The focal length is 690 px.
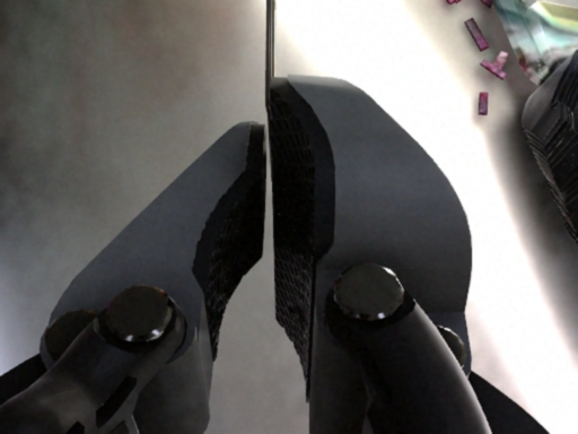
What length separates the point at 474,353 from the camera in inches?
15.12

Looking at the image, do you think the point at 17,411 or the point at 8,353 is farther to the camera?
the point at 8,353

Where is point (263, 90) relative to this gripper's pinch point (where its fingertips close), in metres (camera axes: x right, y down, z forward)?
(-0.012, -0.058, 0.276)

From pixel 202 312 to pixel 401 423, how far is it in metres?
0.035

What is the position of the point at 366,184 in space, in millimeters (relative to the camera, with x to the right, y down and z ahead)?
(9, -4, 84)

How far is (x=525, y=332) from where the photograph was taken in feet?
1.334

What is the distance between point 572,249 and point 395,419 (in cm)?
42.7

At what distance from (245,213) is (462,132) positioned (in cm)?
37.9

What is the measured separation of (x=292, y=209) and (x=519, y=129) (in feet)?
1.393

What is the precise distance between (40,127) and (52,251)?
6.6 cm

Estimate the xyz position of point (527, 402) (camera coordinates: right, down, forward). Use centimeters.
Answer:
(13.3, 10.3, 38.4)

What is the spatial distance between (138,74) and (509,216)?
0.815 ft

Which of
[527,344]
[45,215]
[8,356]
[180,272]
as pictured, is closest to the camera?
[180,272]

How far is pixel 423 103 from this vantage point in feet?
1.513

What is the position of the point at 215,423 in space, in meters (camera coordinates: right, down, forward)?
(-0.033, 0.091, 0.305)

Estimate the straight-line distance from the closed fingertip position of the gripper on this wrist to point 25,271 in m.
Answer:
0.208

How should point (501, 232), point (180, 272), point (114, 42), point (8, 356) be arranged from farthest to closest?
point (501, 232) > point (114, 42) > point (8, 356) > point (180, 272)

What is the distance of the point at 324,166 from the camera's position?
0.279 ft

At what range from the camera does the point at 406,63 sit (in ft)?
1.550

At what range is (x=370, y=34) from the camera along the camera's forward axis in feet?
1.544

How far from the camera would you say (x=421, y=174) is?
8.4 cm

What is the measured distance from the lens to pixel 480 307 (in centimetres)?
40.1

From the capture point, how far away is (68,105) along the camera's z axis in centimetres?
34.7

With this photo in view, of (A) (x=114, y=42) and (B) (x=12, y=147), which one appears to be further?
(A) (x=114, y=42)

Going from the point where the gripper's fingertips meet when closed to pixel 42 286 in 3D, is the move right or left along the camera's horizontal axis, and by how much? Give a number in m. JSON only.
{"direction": "left", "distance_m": 0.105}

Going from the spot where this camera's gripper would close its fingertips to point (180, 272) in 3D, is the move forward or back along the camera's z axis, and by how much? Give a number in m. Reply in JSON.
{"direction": "back", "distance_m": 0.034}
